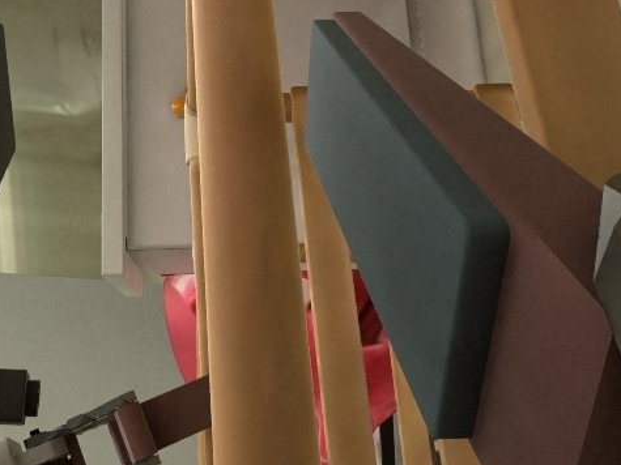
How far does the camera sit from the spot at (286, 408)?
A) 124 millimetres
B) 261 millimetres
C) 548 millimetres
D) 1151 millimetres

A

Work out how far the spot at (560, 141) is from the camera's viewpoint.
A) 837 millimetres
B) 461 millimetres
C) 254 millimetres
D) 140 millimetres

D

The spot at (451, 173) to the spot at (286, 408), how far?
A) 72 millimetres
B) 35 millimetres

A

